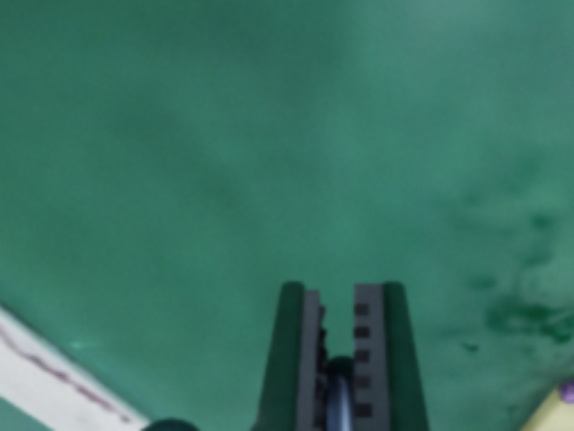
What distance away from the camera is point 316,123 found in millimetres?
143

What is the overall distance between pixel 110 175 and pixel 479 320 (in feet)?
0.391

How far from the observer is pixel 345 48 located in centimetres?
13.0

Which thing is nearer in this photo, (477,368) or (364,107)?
(364,107)

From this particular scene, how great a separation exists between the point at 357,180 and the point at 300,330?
0.077 meters

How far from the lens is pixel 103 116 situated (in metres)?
0.147

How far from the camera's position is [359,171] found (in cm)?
15.2

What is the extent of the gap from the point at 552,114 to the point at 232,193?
8.0 cm

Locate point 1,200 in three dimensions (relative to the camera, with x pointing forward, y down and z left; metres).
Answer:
(0.168, -0.003, 0.073)

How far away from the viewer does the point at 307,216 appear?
164mm

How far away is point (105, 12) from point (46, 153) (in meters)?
0.043

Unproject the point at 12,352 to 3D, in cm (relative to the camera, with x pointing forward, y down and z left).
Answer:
(21.6, 4.7, 9.2)

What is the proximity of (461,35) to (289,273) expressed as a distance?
0.279 ft

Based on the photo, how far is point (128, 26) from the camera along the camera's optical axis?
5.14 inches

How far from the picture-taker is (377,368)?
3.01 inches

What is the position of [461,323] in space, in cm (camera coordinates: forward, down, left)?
(19.3, 3.5, -5.7)

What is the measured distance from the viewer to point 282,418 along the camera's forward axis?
0.072m

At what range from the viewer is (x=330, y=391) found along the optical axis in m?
0.097
